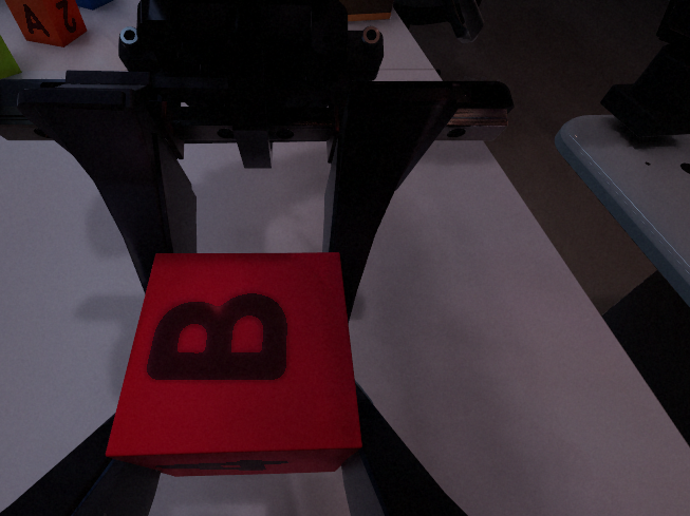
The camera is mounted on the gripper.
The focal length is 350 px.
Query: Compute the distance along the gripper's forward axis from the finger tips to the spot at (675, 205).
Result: Roughly 225 mm
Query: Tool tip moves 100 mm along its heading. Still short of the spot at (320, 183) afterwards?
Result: Yes
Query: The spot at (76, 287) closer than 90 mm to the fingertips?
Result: No
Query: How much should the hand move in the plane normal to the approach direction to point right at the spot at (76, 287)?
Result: Left 133 mm, down 46 mm
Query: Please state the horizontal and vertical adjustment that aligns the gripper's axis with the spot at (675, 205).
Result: Right 369 mm, down 28 mm
